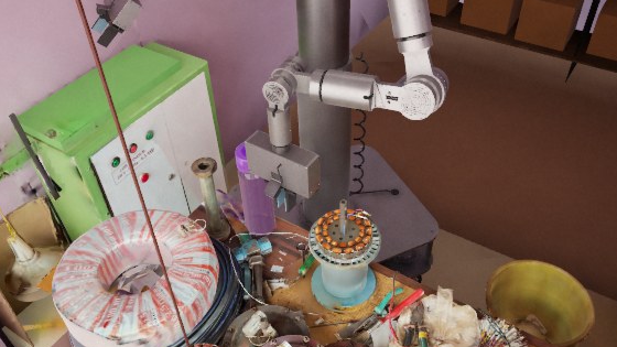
<question>How far does the light blue stator stand at (343, 295) lie from the point of view of this shot? Round it.</question>
<answer>The distance between the lens and the light blue stator stand at (343, 295) is 1.3 metres.</answer>
<question>Need the closer of the copper wound motor stator at (343, 230) and the spot at (123, 46) to the camera.</question>
<answer>Out of the copper wound motor stator at (343, 230) and the spot at (123, 46), closest to the camera is the copper wound motor stator at (343, 230).</answer>
<question>what is distance between the light blue stator stand at (343, 295) and the crumpled plastic bag at (462, 324)
Round it.</question>
<answer>Measured in 3D, the distance from the light blue stator stand at (343, 295) to the crumpled plastic bag at (462, 324) is 0.3 metres.</answer>
<question>For the log: distance between the copper wound motor stator at (343, 230) and the teal handled cutter at (374, 316)? Round it.</question>
<answer>The distance separating the copper wound motor stator at (343, 230) and the teal handled cutter at (374, 316) is roughly 0.2 metres.</answer>
